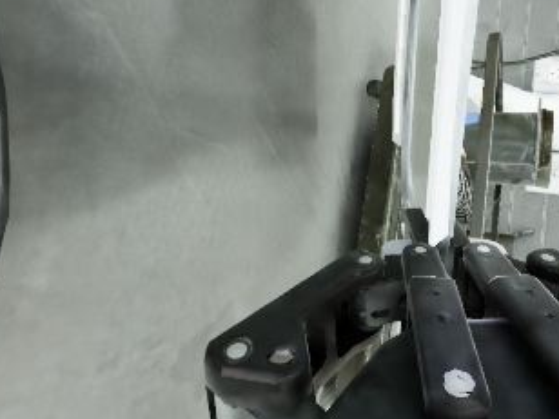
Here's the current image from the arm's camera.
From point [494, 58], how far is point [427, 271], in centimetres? About 25.3 centimetres, straight-line.
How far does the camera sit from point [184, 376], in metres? The camera is 0.219 metres from point [184, 376].
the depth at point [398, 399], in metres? Its depth is about 0.073 metres.
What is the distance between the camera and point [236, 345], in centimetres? I'd say 8.8 centimetres.
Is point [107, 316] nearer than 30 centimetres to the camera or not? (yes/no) yes
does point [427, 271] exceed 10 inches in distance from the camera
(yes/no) no
